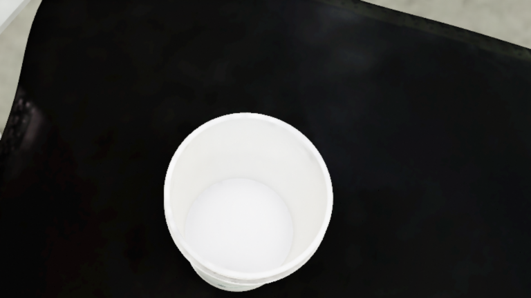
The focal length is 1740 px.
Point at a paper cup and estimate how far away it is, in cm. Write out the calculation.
Position in the image: (229, 209)
Endpoints: (188, 136), (308, 255)
Span in the image = sqrt((308 - 188)**2 + (255 - 136)**2) = 169 px
Physical span ~ 7.6 cm
Distance from the camera = focal length * physical span / span in the image = 1740 * 7.6 / 169 = 78.2 cm
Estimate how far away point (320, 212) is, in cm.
78.4
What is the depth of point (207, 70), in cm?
88.8
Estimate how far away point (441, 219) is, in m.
0.88
